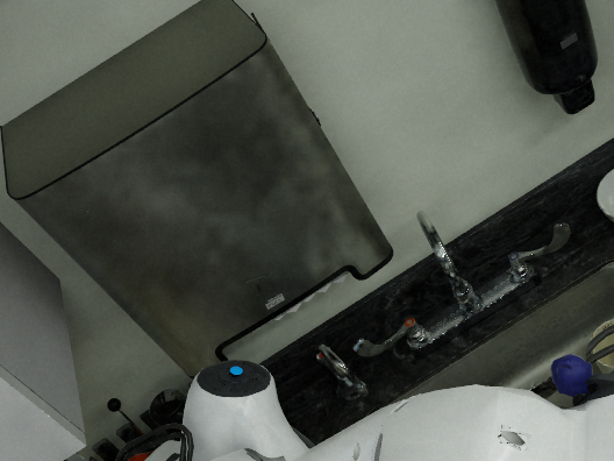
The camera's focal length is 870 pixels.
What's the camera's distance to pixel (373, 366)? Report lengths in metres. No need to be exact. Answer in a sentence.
The distance from the camera to pixel (373, 366) is 1.5 meters.
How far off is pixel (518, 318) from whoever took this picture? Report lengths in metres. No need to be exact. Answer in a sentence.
Pixel (518, 318) sits 1.4 meters from the camera.
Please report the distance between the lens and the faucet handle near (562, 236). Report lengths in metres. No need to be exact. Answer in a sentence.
Along the camera's viewing axis, the faucet handle near (562, 236) is 1.4 meters out.
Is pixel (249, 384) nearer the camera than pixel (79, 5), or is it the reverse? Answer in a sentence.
Between pixel (249, 384) and pixel (79, 5), the one that comes first in depth is pixel (249, 384).
